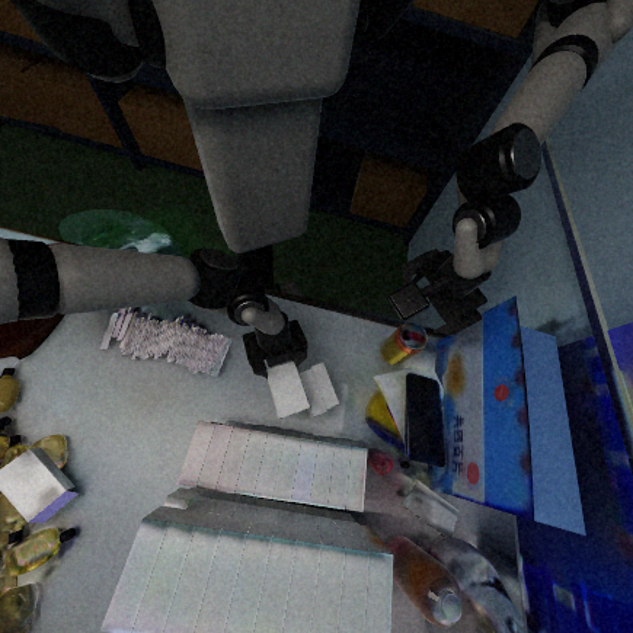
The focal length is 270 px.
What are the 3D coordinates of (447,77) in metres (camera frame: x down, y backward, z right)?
(-1.204, -1.273, 0.662)

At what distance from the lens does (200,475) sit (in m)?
0.431

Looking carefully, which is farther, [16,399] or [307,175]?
[16,399]

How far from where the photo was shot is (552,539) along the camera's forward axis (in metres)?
0.464

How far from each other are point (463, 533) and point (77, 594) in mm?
649

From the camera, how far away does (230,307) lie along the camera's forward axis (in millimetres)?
371

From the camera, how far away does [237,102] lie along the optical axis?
0.285 metres

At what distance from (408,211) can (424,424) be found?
1406 mm

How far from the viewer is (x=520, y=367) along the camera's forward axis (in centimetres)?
40.4

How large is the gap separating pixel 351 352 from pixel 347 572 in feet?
1.287

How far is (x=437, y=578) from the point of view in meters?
0.369

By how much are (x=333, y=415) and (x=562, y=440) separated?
0.402 metres

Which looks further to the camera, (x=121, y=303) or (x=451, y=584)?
(x=451, y=584)

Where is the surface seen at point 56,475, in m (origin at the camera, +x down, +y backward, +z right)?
(0.251, -0.467, -0.415)

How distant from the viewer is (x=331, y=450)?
463 millimetres

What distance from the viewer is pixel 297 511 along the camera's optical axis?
475 mm

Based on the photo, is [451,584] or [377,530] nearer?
[451,584]
